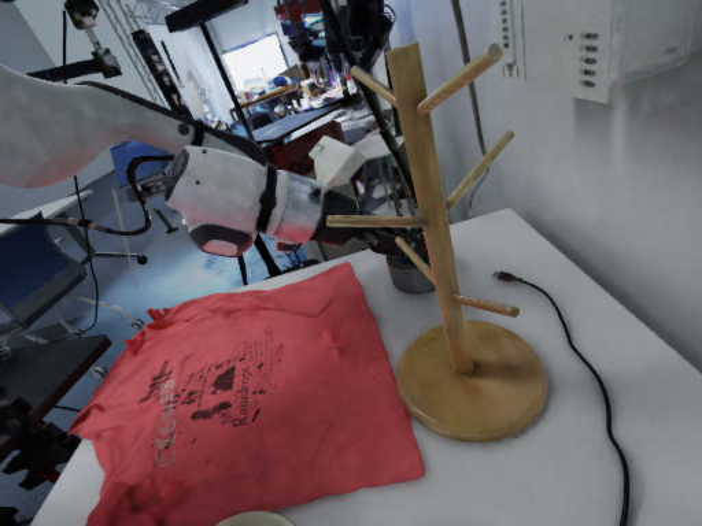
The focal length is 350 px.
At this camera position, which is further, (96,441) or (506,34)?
(96,441)

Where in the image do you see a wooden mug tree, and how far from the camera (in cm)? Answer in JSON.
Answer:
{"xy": [503, 373], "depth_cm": 39.3}

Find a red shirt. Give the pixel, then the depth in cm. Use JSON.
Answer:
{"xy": [307, 376], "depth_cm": 48.7}

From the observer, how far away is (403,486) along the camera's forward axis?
1.115ft

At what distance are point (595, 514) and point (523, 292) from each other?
0.907 feet

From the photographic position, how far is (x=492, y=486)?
1.044ft

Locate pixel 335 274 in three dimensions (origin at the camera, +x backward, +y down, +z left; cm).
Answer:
(-68.2, 2.2, 3.0)

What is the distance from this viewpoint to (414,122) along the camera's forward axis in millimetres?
256

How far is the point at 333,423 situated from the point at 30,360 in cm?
63.8

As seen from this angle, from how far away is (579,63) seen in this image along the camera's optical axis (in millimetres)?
302

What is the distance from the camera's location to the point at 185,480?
0.404 metres

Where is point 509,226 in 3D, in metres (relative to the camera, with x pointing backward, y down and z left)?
(-0.648, -0.066, -0.290)

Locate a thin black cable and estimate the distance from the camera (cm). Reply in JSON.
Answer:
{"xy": [505, 277], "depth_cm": 52.5}

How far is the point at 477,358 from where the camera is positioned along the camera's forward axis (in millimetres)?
419

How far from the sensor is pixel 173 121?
1.489 feet

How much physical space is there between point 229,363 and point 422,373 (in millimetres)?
305

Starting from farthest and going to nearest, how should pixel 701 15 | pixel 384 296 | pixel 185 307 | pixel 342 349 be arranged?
pixel 185 307
pixel 384 296
pixel 342 349
pixel 701 15

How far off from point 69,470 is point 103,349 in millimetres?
222

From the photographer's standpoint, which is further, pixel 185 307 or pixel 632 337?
pixel 185 307

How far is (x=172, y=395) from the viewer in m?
0.530
